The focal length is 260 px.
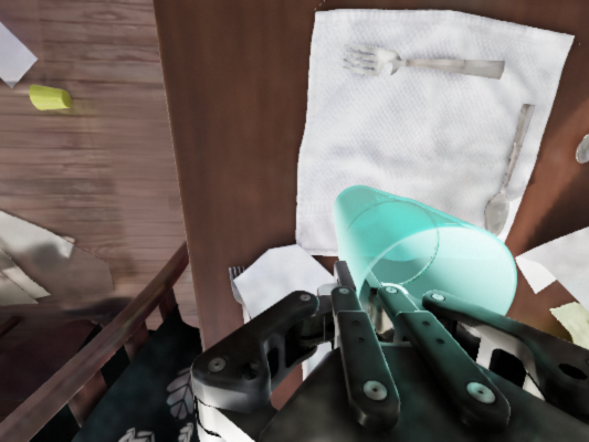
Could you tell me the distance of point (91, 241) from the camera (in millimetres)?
1095

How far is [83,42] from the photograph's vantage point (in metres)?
0.88

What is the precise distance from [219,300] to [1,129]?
1185mm

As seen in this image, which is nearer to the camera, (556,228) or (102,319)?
(556,228)

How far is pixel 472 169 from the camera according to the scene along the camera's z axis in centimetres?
32.5

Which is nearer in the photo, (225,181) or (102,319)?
(225,181)

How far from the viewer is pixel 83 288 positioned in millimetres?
1147

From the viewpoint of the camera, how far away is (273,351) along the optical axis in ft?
0.33

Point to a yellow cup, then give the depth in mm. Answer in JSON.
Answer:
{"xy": [43, 98], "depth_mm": 864}

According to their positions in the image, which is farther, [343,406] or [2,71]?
[2,71]

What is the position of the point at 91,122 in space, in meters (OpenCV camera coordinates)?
(-0.736, -0.358, 0.955)

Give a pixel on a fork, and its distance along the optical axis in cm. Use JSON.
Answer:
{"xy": [459, 65], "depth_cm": 28.2}

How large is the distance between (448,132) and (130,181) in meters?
1.09

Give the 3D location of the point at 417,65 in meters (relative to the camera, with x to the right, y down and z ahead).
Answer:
(0.128, -0.163, 0.276)

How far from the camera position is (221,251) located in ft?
1.11

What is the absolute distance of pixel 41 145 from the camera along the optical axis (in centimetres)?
96.7

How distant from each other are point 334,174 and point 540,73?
0.26 meters

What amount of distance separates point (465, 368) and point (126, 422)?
46.1cm

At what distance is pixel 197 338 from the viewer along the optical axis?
0.55m
